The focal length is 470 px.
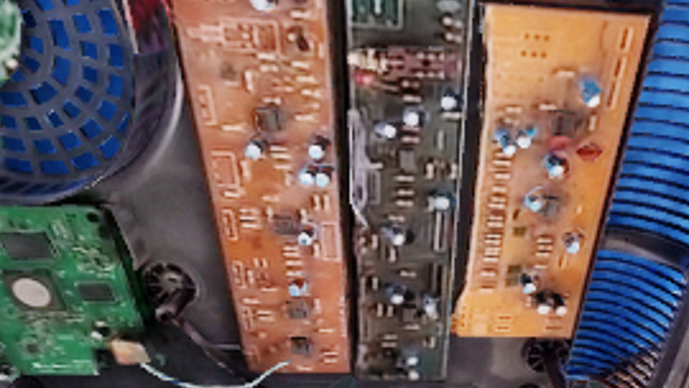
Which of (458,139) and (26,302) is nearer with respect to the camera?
(458,139)

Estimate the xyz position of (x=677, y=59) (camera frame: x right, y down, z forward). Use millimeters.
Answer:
(135, -54, 173)

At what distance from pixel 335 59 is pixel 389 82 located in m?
0.022

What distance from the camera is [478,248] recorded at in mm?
213

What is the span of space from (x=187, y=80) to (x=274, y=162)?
42 millimetres

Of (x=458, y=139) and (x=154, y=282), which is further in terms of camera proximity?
(x=154, y=282)

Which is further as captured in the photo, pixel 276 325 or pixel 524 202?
pixel 276 325

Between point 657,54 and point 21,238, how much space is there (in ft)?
0.910

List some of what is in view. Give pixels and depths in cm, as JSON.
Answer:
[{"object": "long orange-brown circuit board", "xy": [256, 80], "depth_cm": 20.5}, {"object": "yellow-orange circuit board", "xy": [539, 190], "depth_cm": 19.8}, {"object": "green square circuit board", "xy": [19, 292], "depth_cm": 25.3}, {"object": "long dark circuit board", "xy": [404, 14], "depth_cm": 18.5}]

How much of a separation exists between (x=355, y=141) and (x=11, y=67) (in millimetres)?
125

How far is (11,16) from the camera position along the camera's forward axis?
21.2 centimetres

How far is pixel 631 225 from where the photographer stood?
0.650ft

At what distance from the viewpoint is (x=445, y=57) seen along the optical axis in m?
0.187

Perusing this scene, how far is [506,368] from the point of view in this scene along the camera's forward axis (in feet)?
0.787

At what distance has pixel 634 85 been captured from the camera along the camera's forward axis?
0.180 m

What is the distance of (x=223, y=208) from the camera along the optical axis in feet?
0.748

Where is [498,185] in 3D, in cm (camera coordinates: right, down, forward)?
(7.1, -0.3, 20.1)

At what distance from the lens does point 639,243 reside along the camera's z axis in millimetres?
198
